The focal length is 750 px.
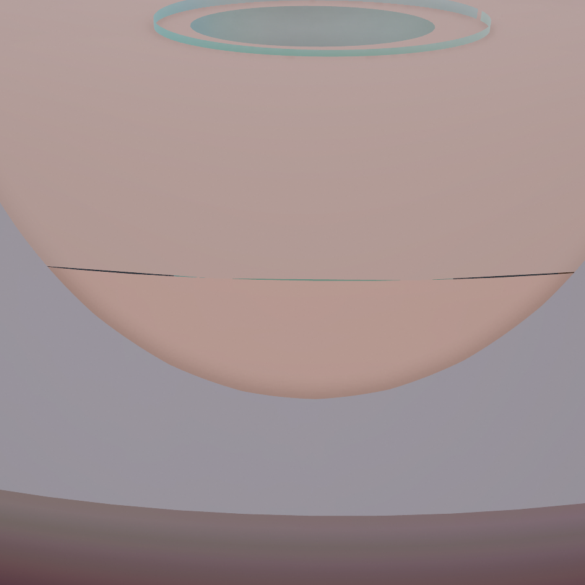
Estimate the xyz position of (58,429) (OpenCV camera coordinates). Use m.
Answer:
(-0.006, 0.003, 0.019)

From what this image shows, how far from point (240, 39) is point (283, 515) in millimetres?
55

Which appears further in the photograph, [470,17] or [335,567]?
[470,17]

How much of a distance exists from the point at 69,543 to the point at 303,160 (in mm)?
15

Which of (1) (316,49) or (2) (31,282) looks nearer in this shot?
(2) (31,282)

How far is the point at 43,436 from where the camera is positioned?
0.75 inches

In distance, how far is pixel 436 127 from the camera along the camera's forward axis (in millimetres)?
32

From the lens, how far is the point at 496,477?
0.062 ft

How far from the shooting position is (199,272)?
2.0 cm

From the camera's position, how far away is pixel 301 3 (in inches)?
2.54

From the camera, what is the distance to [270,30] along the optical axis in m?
0.067

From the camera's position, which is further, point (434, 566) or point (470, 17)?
point (470, 17)

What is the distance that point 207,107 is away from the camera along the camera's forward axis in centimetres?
3.5

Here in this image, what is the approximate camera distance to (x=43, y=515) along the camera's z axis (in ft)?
0.066

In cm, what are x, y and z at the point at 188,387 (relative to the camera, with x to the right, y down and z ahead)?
(-0.2, 0.2, 1.8)

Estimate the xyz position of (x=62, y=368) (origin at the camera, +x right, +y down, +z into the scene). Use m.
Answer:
(-0.005, 0.002, 0.018)

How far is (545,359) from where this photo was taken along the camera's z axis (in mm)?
18
